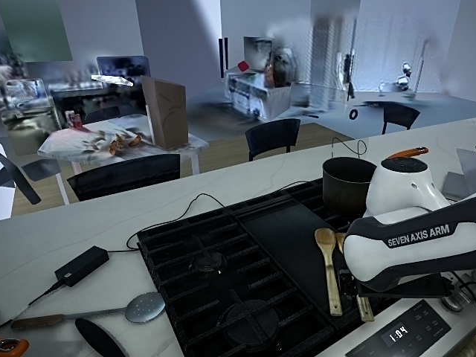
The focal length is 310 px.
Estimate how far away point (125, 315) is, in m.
0.671
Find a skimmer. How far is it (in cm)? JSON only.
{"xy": [140, 314], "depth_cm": 68.2}
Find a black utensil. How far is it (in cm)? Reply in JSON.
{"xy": [110, 350], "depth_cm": 58.4}
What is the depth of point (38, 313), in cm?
67.8
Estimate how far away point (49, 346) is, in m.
0.613
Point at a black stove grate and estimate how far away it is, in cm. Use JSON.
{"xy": [322, 335], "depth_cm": 61.6}
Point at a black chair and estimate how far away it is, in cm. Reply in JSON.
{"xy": [277, 131], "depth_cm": 164.9}
